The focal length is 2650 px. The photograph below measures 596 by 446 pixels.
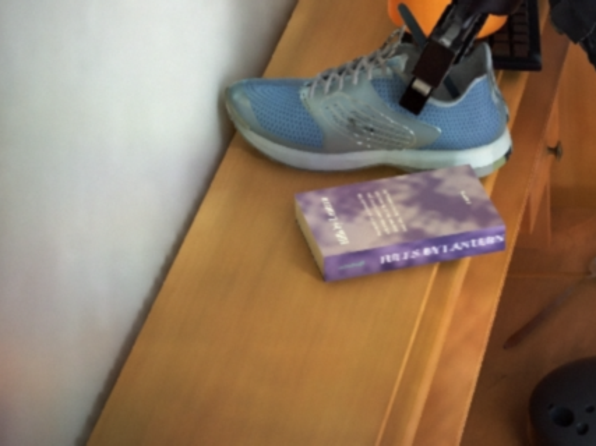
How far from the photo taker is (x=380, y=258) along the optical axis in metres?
2.287

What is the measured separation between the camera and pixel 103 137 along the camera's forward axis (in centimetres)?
214.3

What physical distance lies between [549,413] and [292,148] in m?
0.467

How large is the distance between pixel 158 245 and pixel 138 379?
0.174m

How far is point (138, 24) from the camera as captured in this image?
2.217 m

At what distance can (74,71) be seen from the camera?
205.9 centimetres

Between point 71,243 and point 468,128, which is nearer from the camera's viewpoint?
point 71,243

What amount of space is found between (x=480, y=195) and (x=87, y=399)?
0.420m

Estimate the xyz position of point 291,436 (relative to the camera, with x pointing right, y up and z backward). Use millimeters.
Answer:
(-6, -170, -2107)

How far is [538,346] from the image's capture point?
2.924 m

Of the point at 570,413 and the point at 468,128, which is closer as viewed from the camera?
the point at 468,128

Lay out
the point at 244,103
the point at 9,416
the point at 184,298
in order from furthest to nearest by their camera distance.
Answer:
the point at 244,103 → the point at 184,298 → the point at 9,416

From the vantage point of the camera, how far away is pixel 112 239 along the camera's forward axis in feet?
7.164

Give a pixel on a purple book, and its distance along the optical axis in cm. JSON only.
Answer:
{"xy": [406, 237], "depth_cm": 229.1}

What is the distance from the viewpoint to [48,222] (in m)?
2.020

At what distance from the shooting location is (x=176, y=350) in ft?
7.262

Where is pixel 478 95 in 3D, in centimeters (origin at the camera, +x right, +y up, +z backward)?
(16.1, 11.4, -237.6)

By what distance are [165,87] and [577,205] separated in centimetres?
96.7
